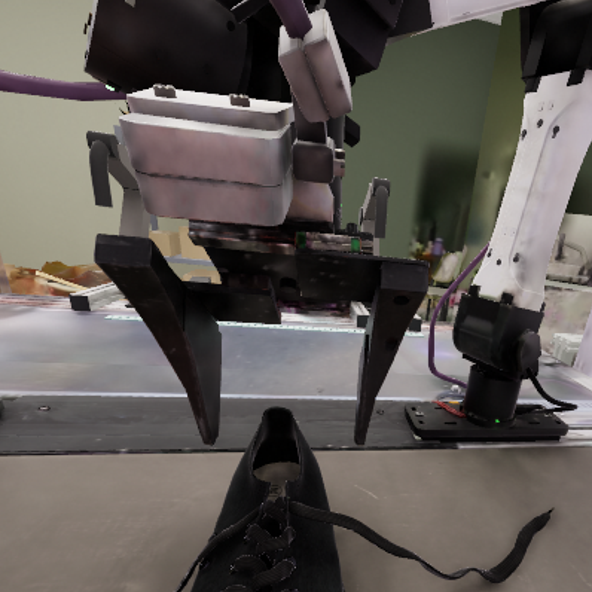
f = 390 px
The photo places the spot at 314,560 at a depth of 18.8 cm.
Between the spot at 225,67 and the spot at 403,421, the one more in the foreground is the spot at 225,67.
The nearer to the camera, of the spot at 457,439 and the lace seen at 493,576, is the lace seen at 493,576.
Comparing how far the spot at 378,583 and the spot at 313,472 are from the camera, the nearer is the spot at 378,583.
